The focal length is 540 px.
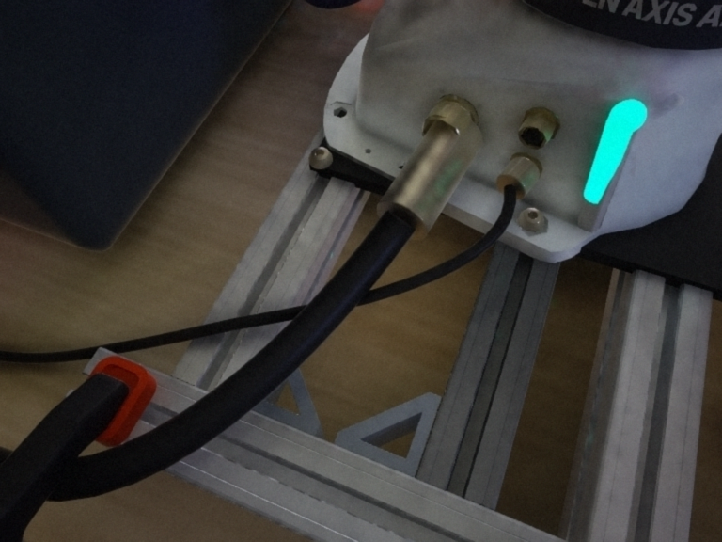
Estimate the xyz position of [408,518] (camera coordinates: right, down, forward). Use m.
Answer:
(0.020, 0.107, 0.231)

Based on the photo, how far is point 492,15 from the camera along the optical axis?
0.234 meters

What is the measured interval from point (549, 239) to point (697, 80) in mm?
94

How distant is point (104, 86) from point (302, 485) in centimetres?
21.1

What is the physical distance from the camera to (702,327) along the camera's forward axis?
0.259 metres

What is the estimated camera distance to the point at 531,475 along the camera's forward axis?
0.265 meters

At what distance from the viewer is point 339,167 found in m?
0.309

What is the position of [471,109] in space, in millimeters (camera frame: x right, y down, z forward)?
(53, -78, 259)

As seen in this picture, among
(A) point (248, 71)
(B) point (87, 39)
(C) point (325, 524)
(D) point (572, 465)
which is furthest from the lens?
(A) point (248, 71)

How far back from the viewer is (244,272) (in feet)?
0.926

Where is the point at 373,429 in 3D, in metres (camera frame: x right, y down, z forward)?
(0.006, 0.071, 0.241)

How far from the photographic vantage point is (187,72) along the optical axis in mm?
320

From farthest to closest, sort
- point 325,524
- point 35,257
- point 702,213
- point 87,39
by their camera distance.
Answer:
1. point 35,257
2. point 702,213
3. point 87,39
4. point 325,524

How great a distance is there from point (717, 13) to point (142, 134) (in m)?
0.271

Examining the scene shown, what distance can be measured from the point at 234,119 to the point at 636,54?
27.3 cm

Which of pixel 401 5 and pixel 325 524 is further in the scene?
pixel 401 5

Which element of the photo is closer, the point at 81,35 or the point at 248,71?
the point at 81,35

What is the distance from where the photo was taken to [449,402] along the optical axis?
0.245 m

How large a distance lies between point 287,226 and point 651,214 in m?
0.194

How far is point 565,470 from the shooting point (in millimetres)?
266

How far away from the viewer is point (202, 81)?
0.338 meters

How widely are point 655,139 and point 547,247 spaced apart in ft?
0.226

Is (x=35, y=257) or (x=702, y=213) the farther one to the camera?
(x=35, y=257)
